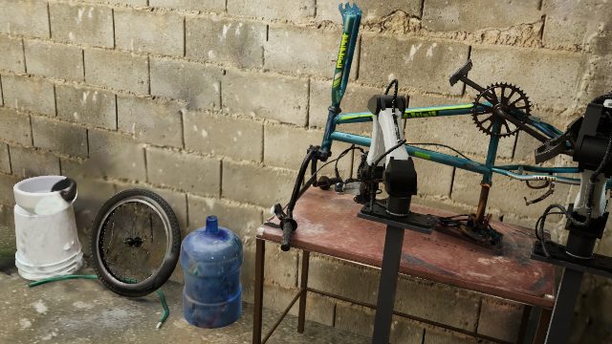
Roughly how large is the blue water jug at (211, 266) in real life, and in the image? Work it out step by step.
Actual size ~ 52.8 cm
Opposite edges: (211, 215), (211, 328)
Apparent size = 328 - 215 = 113 px
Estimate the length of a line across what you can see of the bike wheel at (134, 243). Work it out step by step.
Actual size ~ 53.7 cm
Opposite edges: (134, 188), (134, 297)
Apparent size = 297 - 188 = 109 px
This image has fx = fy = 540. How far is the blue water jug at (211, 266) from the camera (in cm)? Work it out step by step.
Distance from the camera = focal length * actual size / apparent size = 540 * 52.8 / 113 = 252.3 cm
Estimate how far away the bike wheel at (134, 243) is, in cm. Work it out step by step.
Distance from the camera = focal length * actual size / apparent size = 540 * 53.7 / 109 = 266.0 cm
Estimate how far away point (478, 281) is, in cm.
161.5
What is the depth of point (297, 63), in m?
2.26
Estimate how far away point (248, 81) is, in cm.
238.1
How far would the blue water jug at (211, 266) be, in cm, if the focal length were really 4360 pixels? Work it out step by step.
Distance from the camera = focal length * actual size / apparent size = 4360 * 52.8 / 113 = 2037.2 cm
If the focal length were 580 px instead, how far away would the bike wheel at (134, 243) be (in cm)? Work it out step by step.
Distance from the camera = focal length * actual size / apparent size = 580 * 53.7 / 109 = 285.7 cm
